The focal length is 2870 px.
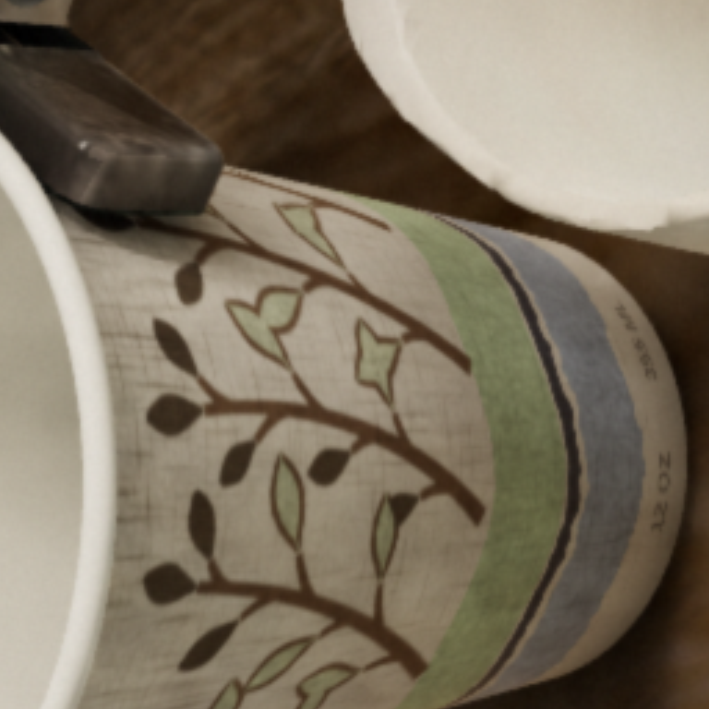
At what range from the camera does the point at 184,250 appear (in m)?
0.30

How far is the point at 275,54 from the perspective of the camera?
1.425 ft

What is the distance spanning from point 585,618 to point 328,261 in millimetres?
66

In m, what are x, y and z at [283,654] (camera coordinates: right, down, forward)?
(-0.008, 0.032, 0.308)

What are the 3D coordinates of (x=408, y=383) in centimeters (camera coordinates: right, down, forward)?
(0.6, 0.3, 32.0)

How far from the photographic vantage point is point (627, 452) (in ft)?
1.16

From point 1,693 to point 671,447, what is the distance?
8.9 cm

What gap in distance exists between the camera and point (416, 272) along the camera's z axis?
0.33 metres

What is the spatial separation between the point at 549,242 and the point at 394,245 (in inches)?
1.83

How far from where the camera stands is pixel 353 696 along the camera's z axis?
12.87 inches

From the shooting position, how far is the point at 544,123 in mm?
271

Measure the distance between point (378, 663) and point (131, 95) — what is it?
0.234ft

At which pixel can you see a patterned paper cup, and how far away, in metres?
[76,477], 0.375 metres

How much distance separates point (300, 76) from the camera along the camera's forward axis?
1.410 feet

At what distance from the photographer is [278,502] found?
29.9 cm
